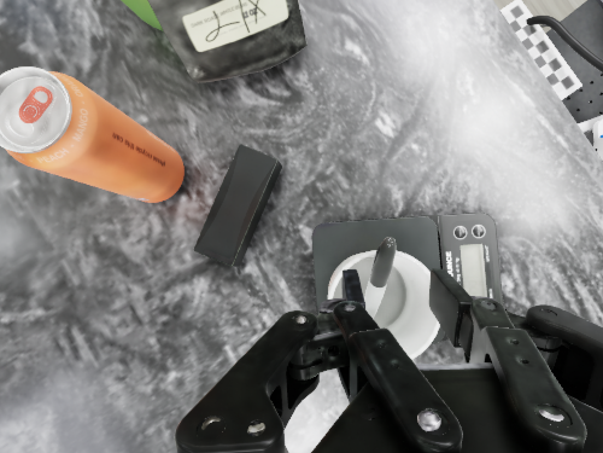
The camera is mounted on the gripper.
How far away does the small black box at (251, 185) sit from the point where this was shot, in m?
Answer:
Around 0.34 metres
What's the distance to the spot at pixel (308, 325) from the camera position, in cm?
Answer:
Around 11 centimetres
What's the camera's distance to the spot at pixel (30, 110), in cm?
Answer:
Around 22 centimetres
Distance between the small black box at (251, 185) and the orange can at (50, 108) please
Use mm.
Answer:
Around 160 millimetres
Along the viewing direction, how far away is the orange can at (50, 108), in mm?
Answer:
Around 224 millimetres
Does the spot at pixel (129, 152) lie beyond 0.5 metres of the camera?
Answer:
No
